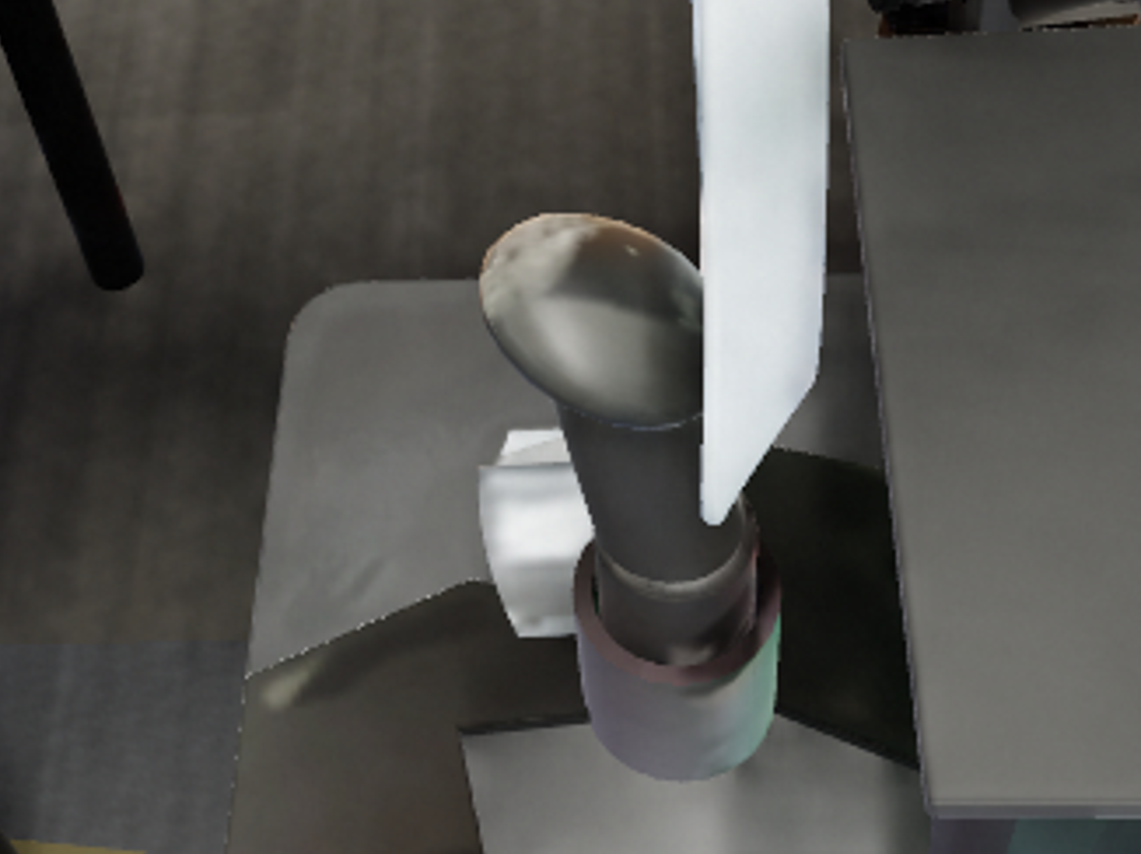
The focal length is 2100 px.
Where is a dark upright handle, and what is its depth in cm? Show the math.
Location: (610, 344)
Endpoints: (479, 298), (821, 306)
Size in pixels = √((821 - 479)² + (306 - 298)²) = 342 px
True size ≈ 4.5 cm
Depth = focal length · true size / size in pixels = 2100 · 4.5 / 342 = 27.6 cm
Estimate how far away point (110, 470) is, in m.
1.403
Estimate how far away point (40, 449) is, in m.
1.421
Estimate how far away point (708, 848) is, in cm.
33.5
